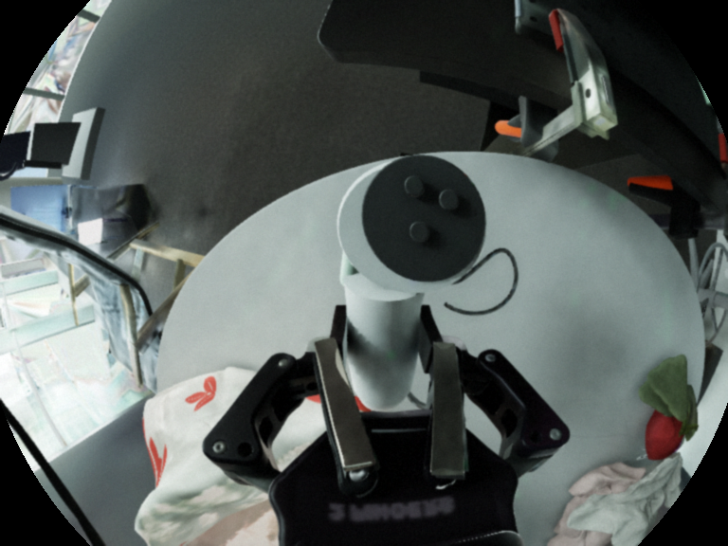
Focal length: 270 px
### Camera distance of the hand controller at [406, 237]? (in centimetres) Number only.
12.1

### Point [568, 449] is how far from the camera? (in centimetres) Number only.
20.4

### In this image, which is closer: point [238, 166] or point [471, 191]?
point [471, 191]

### In terms of depth, which comes first from the camera: point [318, 301] or point [323, 110]?
point [318, 301]

### Can you tell how much farther the camera is from point [369, 119] than from point [464, 162]? (in centimetres) Number only.
69.7

### how far between the hand controller at [406, 237] and point [464, 162]
(in centimetres) Number only.
12.1

